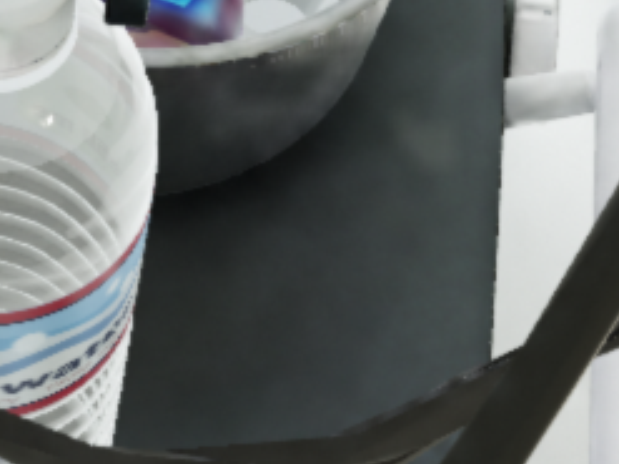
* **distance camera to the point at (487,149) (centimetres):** 72.6
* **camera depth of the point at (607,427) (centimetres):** 68.5
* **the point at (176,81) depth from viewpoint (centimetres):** 64.8
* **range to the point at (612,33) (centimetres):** 74.3
